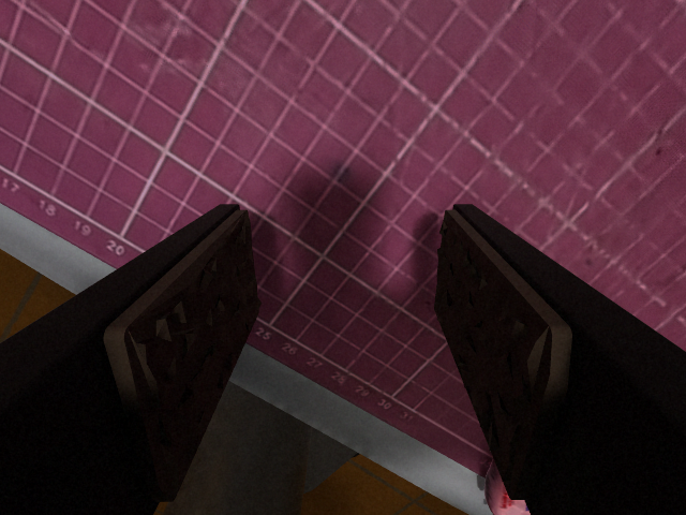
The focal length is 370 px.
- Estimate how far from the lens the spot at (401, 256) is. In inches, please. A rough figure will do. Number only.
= 4
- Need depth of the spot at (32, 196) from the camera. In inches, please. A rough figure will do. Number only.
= 4
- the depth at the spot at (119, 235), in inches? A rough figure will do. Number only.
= 4
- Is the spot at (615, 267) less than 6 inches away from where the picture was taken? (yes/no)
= yes
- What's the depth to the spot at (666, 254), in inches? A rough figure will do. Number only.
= 4
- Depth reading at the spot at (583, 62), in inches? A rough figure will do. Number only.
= 3
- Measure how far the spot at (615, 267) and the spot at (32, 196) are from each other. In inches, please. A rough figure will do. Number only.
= 7
